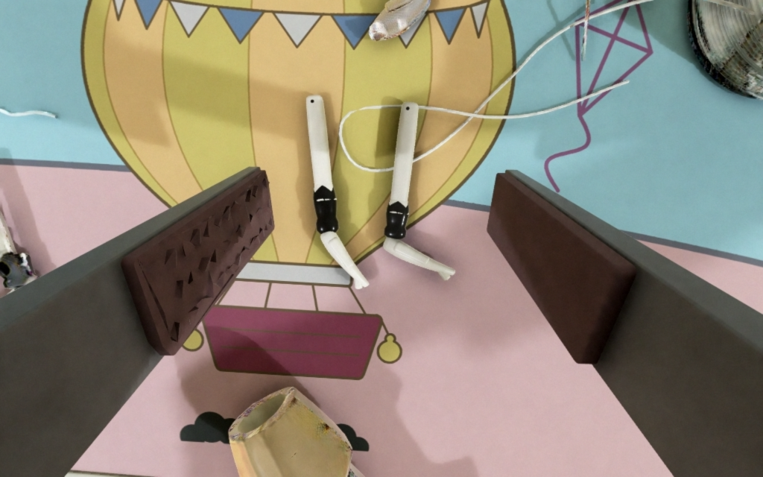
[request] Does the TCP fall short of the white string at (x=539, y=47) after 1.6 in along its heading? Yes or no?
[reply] Yes.
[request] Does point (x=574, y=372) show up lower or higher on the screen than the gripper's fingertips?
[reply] In the picture, point (x=574, y=372) appears lower than the gripper's fingertips.
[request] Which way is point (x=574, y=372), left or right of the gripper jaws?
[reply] My answer: right.
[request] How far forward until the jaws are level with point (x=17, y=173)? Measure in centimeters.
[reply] That'd be 5.8 cm.
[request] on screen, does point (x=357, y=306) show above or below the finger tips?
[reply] Point (x=357, y=306) appears below the finger tips in the frame.
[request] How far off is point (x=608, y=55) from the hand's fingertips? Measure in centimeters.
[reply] 13.7 cm from the fingertips.
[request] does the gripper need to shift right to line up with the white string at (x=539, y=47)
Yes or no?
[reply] Yes.
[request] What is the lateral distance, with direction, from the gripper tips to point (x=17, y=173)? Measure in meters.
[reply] I'd say 0.183 m to the left.
